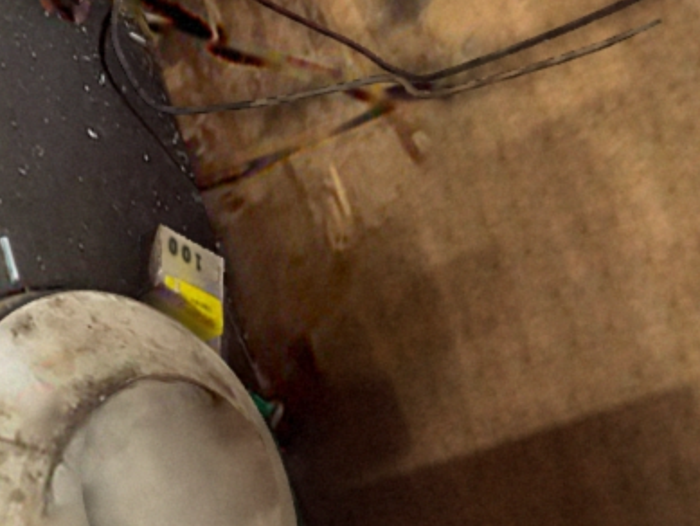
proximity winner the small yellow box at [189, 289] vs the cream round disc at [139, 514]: The cream round disc
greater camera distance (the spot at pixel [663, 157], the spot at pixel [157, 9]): The spot at pixel [157, 9]
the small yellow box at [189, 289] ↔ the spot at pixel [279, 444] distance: 4 inches
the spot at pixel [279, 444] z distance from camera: 22 inches
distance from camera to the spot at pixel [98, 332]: 18 inches
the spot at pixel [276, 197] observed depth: 22 inches
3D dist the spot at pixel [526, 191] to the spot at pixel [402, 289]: 3 inches
